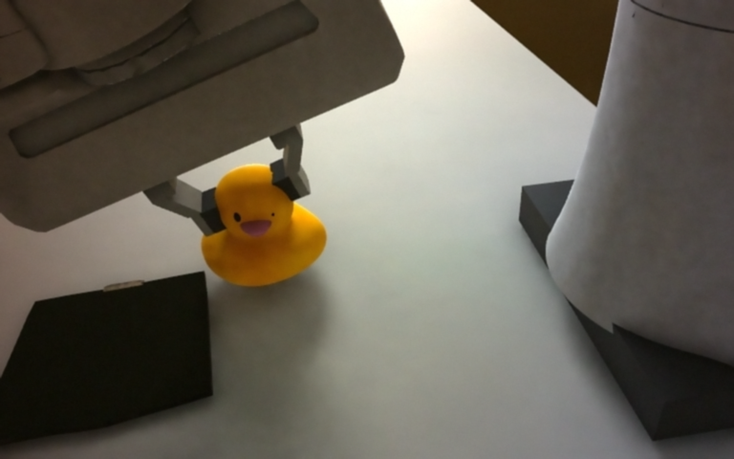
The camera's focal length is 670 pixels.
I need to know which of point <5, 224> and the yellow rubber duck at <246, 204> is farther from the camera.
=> point <5, 224>
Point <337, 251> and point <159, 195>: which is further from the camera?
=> point <337, 251>
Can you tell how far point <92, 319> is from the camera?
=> around 14.3in
